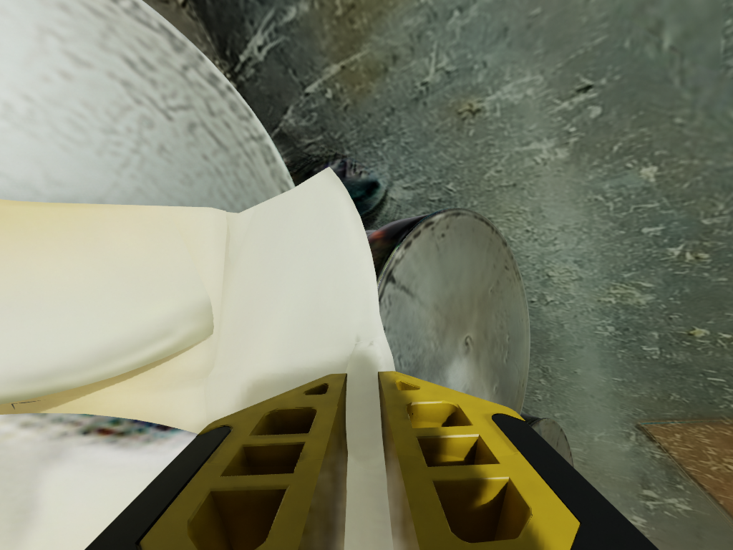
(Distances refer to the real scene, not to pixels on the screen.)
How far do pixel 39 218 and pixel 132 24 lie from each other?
0.140m

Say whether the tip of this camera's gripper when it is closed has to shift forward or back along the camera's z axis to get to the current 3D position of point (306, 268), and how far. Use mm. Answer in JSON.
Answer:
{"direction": "forward", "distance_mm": 38}

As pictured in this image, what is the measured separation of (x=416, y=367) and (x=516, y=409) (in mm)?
268

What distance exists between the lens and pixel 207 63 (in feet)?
0.741

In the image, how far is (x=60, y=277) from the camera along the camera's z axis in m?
0.143

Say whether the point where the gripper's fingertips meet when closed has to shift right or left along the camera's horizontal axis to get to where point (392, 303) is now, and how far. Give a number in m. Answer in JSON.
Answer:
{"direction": "right", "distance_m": 0.028}

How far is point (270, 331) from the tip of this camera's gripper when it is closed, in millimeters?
52

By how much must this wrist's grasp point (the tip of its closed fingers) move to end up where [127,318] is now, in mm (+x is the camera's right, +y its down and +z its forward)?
(-108, -13, 54)

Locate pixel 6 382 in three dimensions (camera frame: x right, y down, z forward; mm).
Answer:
(-141, 42, 126)

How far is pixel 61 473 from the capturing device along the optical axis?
125mm

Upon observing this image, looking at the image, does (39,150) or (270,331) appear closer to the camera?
(270,331)

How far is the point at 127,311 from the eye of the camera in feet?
0.487

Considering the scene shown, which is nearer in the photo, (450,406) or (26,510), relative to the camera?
(450,406)

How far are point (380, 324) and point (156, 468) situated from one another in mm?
115

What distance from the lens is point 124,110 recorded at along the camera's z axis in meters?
0.198

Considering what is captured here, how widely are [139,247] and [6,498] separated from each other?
0.107 meters

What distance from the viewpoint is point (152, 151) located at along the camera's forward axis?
207 mm

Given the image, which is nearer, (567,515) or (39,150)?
(567,515)

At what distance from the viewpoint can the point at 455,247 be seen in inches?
16.13

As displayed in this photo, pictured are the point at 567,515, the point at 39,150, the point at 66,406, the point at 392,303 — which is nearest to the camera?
the point at 567,515

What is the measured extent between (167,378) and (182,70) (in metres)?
0.200

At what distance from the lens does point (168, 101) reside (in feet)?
0.696

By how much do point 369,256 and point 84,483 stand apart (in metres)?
0.142

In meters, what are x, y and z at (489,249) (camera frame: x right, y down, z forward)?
(0.179, -0.037, 0.468)

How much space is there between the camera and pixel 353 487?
0.101m

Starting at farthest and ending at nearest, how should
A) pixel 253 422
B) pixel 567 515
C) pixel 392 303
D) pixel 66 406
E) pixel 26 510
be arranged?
pixel 392 303 → pixel 66 406 → pixel 26 510 → pixel 253 422 → pixel 567 515

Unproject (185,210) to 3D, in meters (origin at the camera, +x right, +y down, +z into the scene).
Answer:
(-0.096, -0.034, 0.171)
